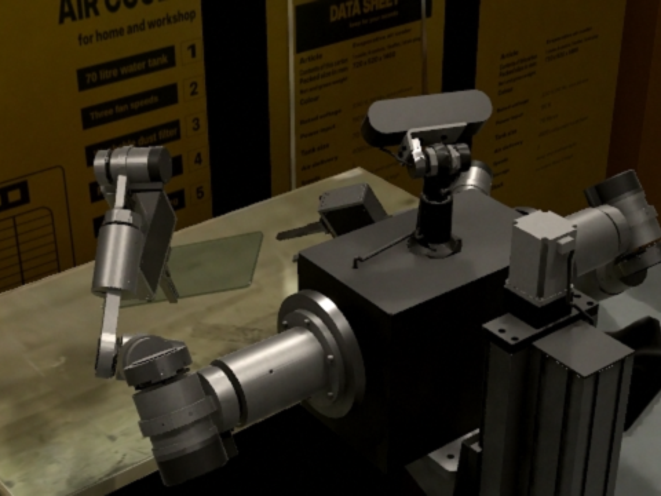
**What depth would a depth sensor at the camera report for the translucent rectangular panel located at (x=233, y=266)?**
2.00 m

**What depth would a depth sensor at the camera report for pixel (x=62, y=255)?**
2.45 m

**What depth would a depth sensor at the camera report for pixel (x=87, y=84)?**
2.33 m

**What depth would a depth sensor at the camera report for pixel (x=347, y=448)?**
2.65 m

